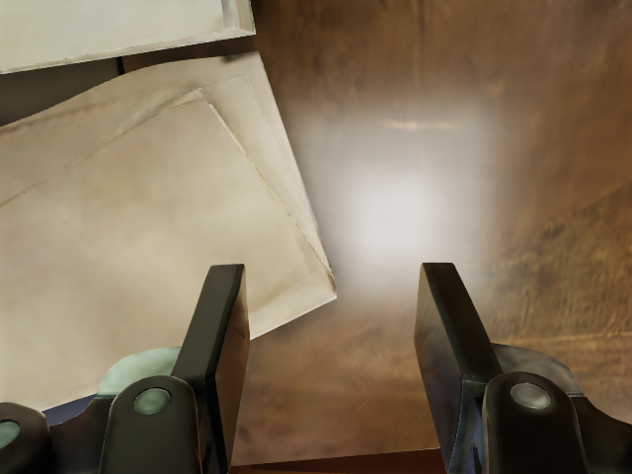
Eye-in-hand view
- How far is point <57, 103> from where the picture was taken? Reply in plain English.
- The camera is separated from point <57, 103> by 19.9 cm.
- How far is point <627, 118> from where the picture was taken? Reply in plain English.
- The camera is separated from point <627, 118> by 21.0 cm.
- How far is point <213, 408> from where the picture was taken? Reply in plain English.
- The camera is separated from point <213, 408> by 8.5 cm.
- How far is point <585, 435> from where the picture was taken? Reply in plain English.
- The camera is separated from point <585, 435> by 7.6 cm.
- How far is point <190, 243> from where the picture was taken? Reply in plain English.
- The camera is separated from point <190, 243> by 21.6 cm.
- How far is point <384, 130> from where the picture was taken? Reply in plain English.
- The camera is separated from point <384, 130> by 20.7 cm.
- How long would a straight line from point <213, 408> to point <585, 435> be? Reply in plain English.
- Point <213, 408> and point <585, 435> sit about 5.4 cm from each other.
- Estimate the real-world distance between point <190, 243> and point <627, 118>. Reply in plain English.
- The straight-line distance between point <190, 243> and point <627, 118> is 17.6 cm.
